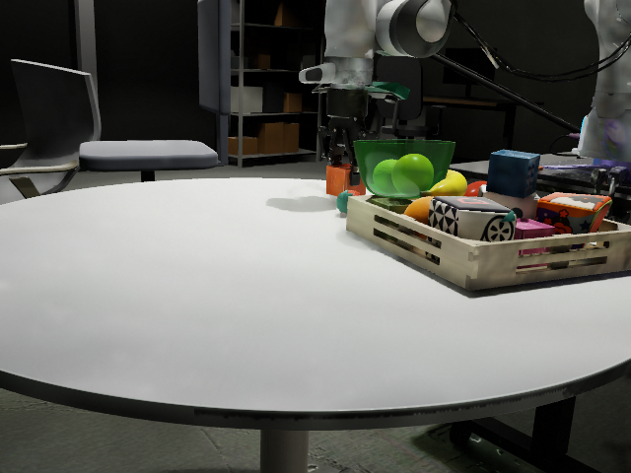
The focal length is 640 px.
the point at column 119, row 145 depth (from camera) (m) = 2.30
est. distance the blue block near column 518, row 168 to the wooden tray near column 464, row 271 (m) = 0.21
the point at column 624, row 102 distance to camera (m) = 1.32
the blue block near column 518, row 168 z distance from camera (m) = 0.86
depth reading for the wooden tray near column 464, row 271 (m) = 0.73
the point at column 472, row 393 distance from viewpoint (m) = 0.50
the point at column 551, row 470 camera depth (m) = 1.49
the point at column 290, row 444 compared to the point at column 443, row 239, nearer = point at column 443, row 239
